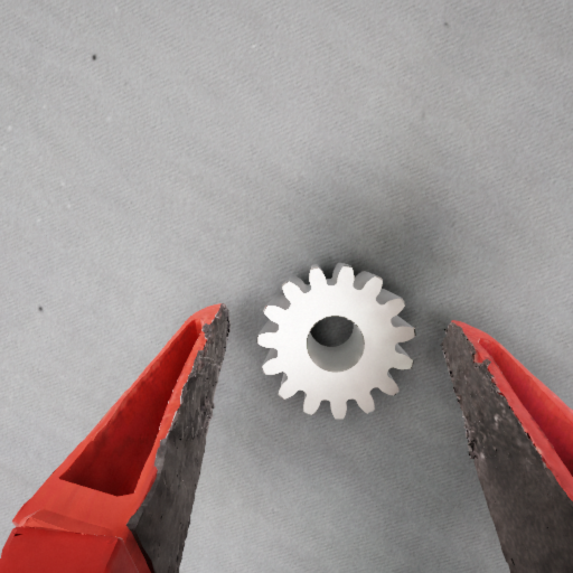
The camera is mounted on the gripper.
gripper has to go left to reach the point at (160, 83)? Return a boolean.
true
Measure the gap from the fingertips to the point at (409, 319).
approx. 3.1 centimetres
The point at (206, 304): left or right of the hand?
left
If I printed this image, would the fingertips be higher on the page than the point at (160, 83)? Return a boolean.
false
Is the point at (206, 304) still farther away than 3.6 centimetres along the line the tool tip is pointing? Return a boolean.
false
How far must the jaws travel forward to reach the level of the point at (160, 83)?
approx. 5.0 centimetres
